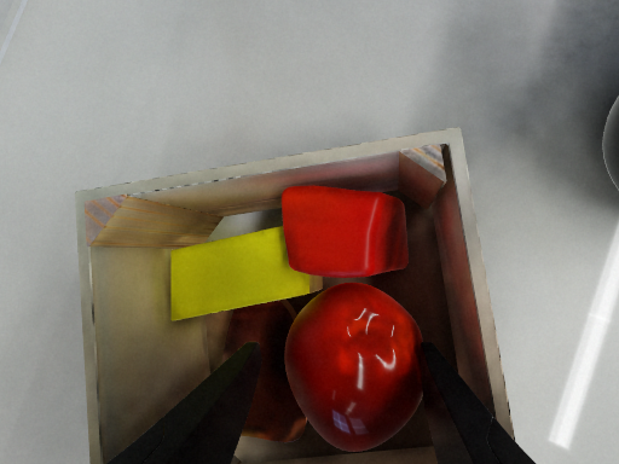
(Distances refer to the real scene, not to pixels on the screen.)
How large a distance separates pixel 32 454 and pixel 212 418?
0.18 m

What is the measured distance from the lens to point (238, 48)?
0.18 m

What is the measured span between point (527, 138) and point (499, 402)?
0.12m

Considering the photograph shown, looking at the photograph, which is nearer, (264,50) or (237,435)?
(237,435)

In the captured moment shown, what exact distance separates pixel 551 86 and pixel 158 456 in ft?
0.68

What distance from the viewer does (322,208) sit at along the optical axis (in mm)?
116

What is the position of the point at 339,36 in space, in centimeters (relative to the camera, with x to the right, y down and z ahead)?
(1.9, -10.8, 16.5)

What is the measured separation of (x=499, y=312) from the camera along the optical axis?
133mm

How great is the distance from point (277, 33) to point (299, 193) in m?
0.11

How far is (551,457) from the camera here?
4.84 inches

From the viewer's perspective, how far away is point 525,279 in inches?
5.14

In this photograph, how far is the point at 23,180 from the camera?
0.21m

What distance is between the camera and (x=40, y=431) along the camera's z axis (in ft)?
0.65

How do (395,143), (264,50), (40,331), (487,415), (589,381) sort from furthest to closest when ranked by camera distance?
(40,331), (264,50), (589,381), (395,143), (487,415)

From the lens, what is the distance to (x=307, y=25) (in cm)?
17.1

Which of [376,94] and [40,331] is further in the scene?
[40,331]

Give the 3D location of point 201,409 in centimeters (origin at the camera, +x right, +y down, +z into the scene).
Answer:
(-2.6, 4.7, 8.8)
